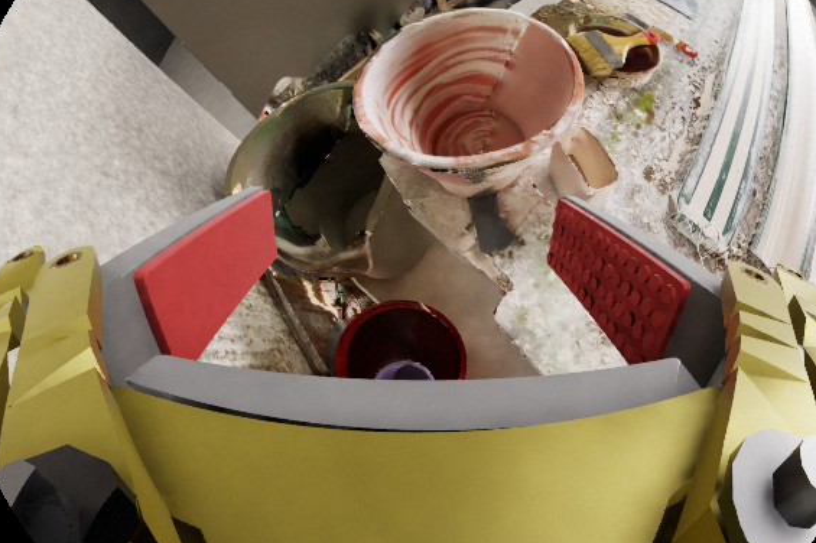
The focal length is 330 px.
**Operator check: the surface at (545, 135) left or right of TCP?
A: right B: left**
A

**Gripper-to-surface at (563, 48) alignment offset, please.
A: right 7.1 inches and down 5.1 inches B: left 7.1 inches and down 5.1 inches C: left 7.1 inches and up 5.1 inches D: right 7.1 inches and up 5.1 inches**
D

**How far in front of the tool tip does the surface at (545, 135) sit along the gripper's axis, ignoring sideways offset?
A: 15.2 inches B: 10.8 inches C: 7.6 inches**
C

**Is the surface at (589, 178) less than 30 inches from the gripper's fingertips?
A: Yes B: No**
A

